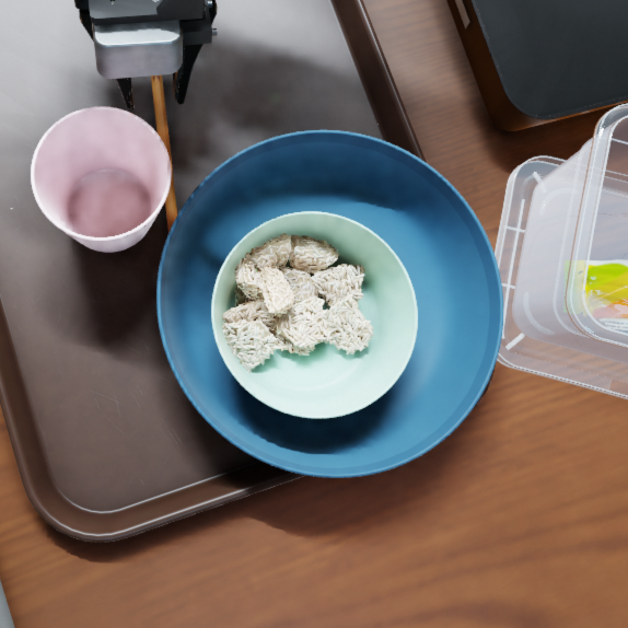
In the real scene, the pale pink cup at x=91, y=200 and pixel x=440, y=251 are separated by 224 millimetres, point to point.
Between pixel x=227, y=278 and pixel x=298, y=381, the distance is 80 millimetres.
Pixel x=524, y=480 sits 530 millimetres from the camera.
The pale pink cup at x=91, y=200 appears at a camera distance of 486 millimetres.
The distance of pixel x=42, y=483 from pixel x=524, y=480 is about 299 millimetres.
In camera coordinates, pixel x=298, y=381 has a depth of 496 millimetres.
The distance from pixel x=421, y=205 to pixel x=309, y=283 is 87 millimetres.
